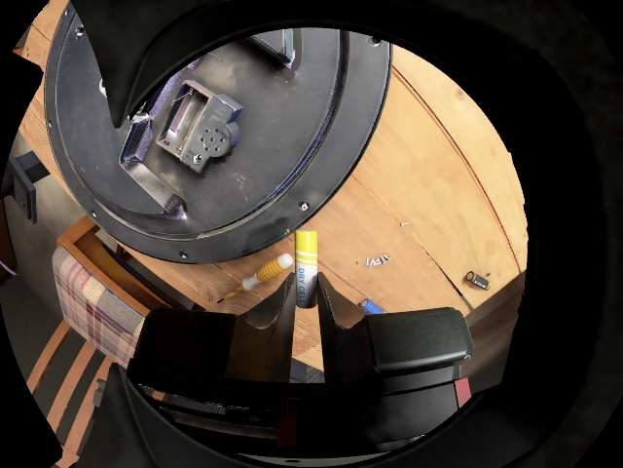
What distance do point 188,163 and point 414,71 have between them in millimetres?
201

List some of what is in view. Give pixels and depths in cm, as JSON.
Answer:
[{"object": "plaid seat cushion", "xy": [92, 322], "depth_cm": 34.4}, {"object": "yellow screwdriver", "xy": [245, 285], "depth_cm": 27.4}, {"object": "grey perforated block", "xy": [211, 121], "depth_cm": 14.7}]

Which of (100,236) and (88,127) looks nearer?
(88,127)

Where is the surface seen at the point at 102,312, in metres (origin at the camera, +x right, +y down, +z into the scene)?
(-0.388, 0.145, 0.313)

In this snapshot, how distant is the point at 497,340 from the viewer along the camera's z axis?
114.7 cm

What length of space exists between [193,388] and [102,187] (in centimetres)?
24.2

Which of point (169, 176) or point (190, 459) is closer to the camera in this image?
point (190, 459)

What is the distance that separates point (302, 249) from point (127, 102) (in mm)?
134

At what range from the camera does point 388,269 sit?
0.27 metres

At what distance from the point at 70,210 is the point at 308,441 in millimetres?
1421

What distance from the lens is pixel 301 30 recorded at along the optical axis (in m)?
0.12

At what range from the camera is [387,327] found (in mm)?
36

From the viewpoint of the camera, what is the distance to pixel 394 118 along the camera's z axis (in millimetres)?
185

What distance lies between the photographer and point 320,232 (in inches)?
9.79

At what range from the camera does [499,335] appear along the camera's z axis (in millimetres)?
1117

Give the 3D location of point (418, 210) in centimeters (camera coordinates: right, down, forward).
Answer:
(10.8, -2.4, 22.9)

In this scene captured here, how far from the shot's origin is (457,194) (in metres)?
0.22

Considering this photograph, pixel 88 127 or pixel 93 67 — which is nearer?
pixel 93 67
